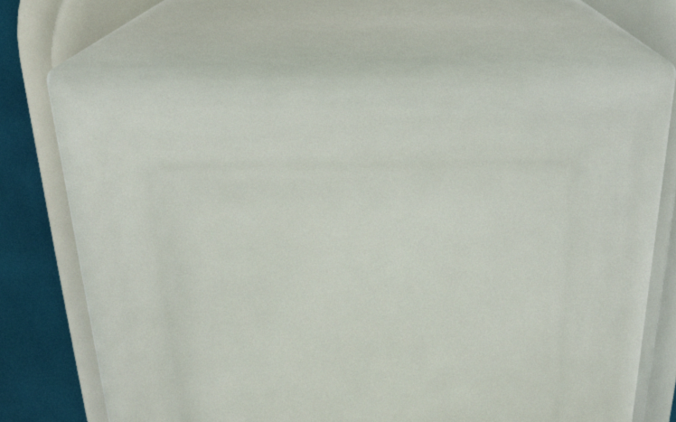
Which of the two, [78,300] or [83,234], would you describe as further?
[78,300]

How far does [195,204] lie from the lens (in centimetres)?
10.3

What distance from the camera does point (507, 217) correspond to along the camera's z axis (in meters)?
0.10

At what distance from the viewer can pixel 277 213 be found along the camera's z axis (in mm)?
103

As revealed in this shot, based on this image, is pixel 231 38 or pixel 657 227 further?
pixel 657 227

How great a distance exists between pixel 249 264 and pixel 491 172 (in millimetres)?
34

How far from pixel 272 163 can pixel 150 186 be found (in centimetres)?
1.6

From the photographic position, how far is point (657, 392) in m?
0.16

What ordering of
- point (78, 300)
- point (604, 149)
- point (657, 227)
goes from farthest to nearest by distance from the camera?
1. point (78, 300)
2. point (657, 227)
3. point (604, 149)

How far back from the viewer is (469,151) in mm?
97

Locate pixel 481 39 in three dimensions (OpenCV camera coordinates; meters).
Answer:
(0.018, -0.022, 0.102)

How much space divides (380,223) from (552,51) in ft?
0.10

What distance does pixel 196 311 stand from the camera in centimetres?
10.9

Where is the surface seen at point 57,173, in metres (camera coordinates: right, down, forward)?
(-0.053, -0.007, 0.155)

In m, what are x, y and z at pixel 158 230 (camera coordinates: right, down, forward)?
(-0.023, 0.003, 0.105)

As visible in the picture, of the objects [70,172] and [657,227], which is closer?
[70,172]

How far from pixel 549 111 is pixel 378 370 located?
43 millimetres

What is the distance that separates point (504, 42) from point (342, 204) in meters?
0.03

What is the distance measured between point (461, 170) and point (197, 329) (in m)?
0.04

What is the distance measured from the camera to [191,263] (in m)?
0.11

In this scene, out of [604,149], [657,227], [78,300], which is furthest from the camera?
[78,300]

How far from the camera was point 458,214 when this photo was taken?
101 millimetres

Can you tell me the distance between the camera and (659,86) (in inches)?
3.69
